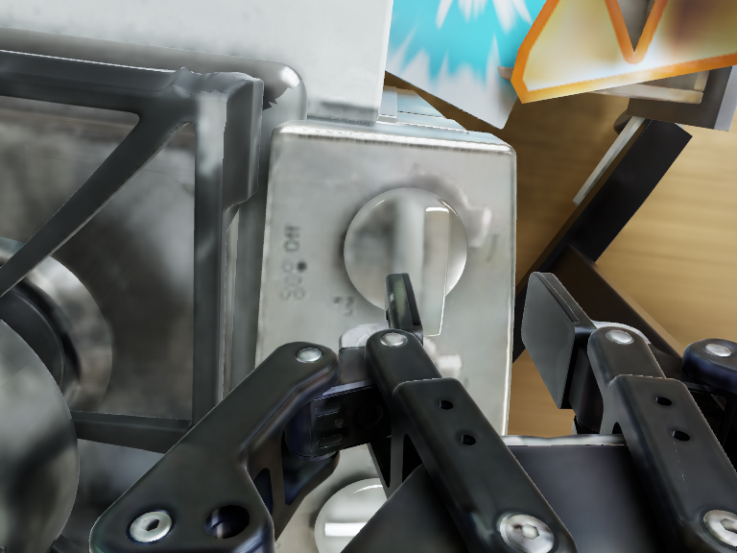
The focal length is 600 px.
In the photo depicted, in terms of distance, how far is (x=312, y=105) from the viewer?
0.246 metres

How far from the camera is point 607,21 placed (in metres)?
0.687

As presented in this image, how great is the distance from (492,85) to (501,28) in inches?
2.89

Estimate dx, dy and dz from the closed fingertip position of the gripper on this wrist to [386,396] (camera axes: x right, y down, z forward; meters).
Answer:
(-0.025, 0.015, -0.063)

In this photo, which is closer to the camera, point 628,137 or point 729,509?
point 729,509

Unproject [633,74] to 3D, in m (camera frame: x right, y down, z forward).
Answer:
(0.310, -0.236, 0.698)

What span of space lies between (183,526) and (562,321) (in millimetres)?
99

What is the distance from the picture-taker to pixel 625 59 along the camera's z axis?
2.289 feet

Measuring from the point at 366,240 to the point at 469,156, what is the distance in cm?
5.6

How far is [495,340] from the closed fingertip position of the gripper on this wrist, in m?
0.113

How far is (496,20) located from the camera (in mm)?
746

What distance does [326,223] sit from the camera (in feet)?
0.772

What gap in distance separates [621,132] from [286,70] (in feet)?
3.108

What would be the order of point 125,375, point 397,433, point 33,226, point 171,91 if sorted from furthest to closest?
1. point 125,375
2. point 33,226
3. point 171,91
4. point 397,433

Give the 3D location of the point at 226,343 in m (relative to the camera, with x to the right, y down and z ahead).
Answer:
(-0.072, 0.034, 0.303)

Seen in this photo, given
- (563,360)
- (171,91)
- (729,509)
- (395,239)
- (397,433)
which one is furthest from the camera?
(395,239)

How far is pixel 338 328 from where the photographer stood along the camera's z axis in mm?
253

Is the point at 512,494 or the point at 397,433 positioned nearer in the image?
the point at 512,494

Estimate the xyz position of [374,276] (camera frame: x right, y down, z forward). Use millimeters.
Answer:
(2, 0, 239)

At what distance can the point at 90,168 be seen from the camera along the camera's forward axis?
0.285 m

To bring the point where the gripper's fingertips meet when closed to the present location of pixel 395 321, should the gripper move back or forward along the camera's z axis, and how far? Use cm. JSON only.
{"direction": "back", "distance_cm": 3.4}

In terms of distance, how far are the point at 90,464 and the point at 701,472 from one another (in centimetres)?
33.7

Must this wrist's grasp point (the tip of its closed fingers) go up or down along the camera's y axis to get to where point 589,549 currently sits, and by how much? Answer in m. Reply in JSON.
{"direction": "down", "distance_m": 0.029}

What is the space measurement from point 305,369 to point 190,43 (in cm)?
17.9

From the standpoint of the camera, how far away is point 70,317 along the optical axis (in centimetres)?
30.2

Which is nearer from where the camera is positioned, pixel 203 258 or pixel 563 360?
pixel 563 360

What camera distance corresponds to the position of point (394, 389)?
0.108 m
